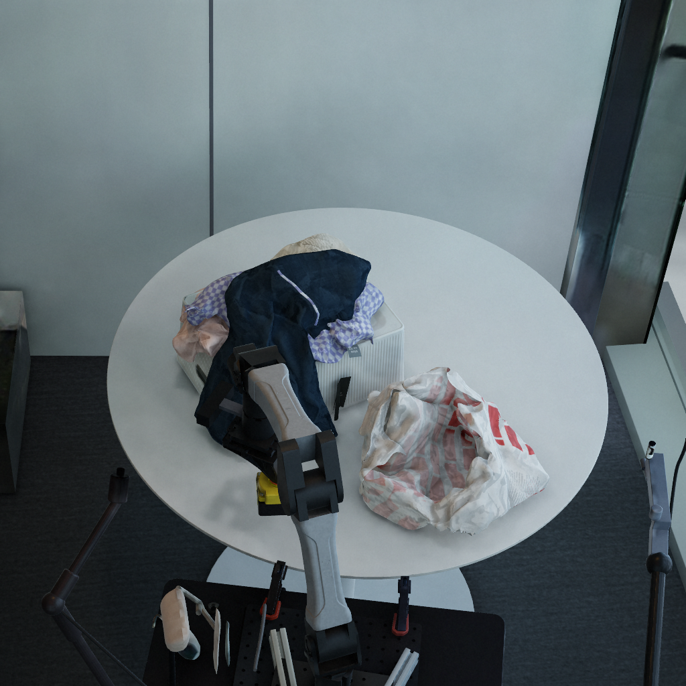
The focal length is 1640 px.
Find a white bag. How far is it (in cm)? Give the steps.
Pixel: (494, 471)
Edges: (387, 385), (485, 529)
Size in the image = sqrt((485 - 387)^2 + (529 - 385)^2) = 174 px
True size: about 32.4 cm
Distance = focal length * true size / size in the image = 1640 * 32.4 / 174 = 305.4 cm
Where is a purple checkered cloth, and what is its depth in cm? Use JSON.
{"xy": [325, 344], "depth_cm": 306.0}
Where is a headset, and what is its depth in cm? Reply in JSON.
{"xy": [181, 637], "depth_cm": 255.0}
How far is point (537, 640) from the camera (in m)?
3.858
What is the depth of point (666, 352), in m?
4.465
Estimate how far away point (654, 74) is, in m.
3.819
